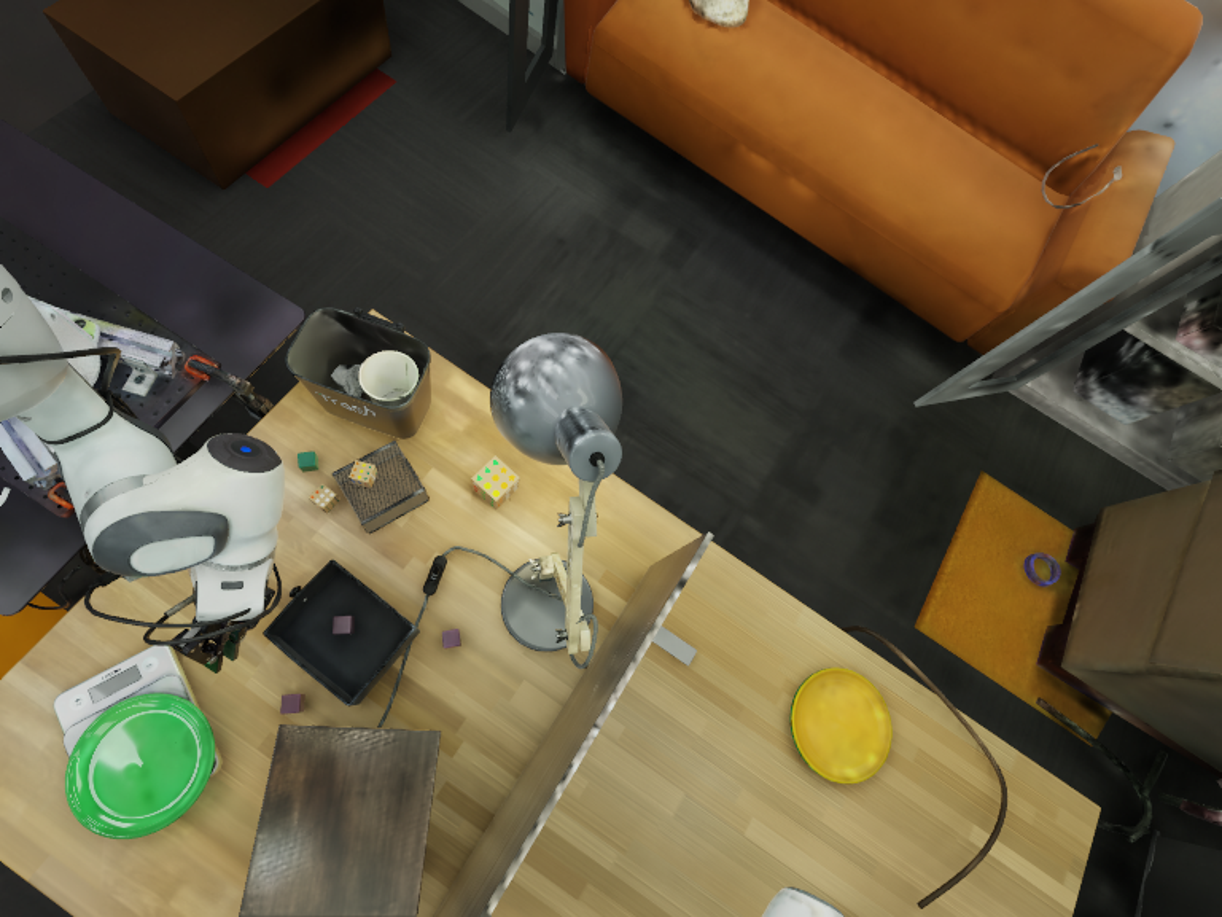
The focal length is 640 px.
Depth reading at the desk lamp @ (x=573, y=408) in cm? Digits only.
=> 65.6
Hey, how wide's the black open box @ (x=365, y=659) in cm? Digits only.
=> 18.8
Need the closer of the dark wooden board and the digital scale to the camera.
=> dark wooden board
